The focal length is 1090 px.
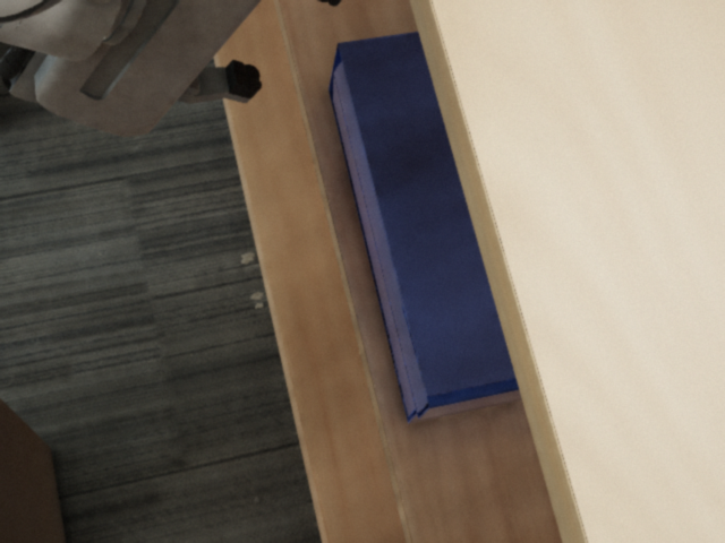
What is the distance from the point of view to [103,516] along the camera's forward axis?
1.108 metres

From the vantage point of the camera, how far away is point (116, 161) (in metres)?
1.224

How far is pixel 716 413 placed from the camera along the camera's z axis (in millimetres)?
280

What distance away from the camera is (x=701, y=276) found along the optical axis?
291 mm

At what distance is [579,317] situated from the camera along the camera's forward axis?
283 mm

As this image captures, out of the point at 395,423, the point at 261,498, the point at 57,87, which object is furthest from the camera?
the point at 261,498

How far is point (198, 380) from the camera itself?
1162 millimetres

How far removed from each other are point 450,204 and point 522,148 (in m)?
0.353

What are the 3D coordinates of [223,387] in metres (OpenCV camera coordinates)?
(-0.148, 0.124, 1.163)

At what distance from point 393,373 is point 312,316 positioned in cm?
43.6

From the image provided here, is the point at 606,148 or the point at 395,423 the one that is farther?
the point at 395,423

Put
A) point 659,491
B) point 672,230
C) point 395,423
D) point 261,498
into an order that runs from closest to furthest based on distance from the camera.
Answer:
point 659,491 < point 672,230 < point 395,423 < point 261,498

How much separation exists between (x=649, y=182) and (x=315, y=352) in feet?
2.723

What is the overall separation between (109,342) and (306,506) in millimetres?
273

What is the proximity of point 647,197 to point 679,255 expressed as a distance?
0.018 m

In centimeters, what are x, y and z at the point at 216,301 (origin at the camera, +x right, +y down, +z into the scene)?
(-15.9, 3.3, 119.0)

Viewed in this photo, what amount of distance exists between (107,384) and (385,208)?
60.0 cm

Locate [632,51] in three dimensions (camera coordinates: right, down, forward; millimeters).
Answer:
(77, -63, 309)

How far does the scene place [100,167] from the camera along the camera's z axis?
1.219 m

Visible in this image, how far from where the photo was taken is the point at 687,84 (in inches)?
12.14

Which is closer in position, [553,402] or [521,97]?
[553,402]

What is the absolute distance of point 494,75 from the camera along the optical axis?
0.989ft
